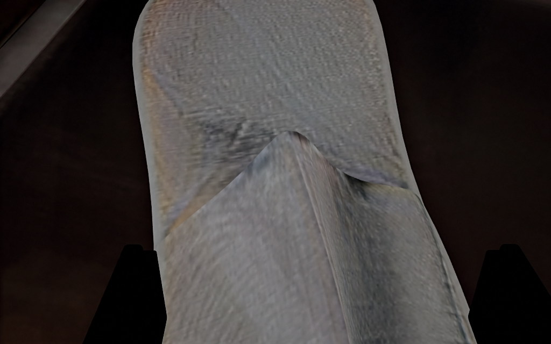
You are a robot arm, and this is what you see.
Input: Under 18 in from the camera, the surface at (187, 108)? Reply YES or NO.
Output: YES.
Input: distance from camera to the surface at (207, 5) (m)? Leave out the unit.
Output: 0.28
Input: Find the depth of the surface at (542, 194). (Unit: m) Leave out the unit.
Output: 0.23
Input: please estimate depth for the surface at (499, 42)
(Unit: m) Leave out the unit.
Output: 0.28
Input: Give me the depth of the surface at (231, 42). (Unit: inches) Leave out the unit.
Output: 10
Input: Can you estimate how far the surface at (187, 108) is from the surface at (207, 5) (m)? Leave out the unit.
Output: 0.07
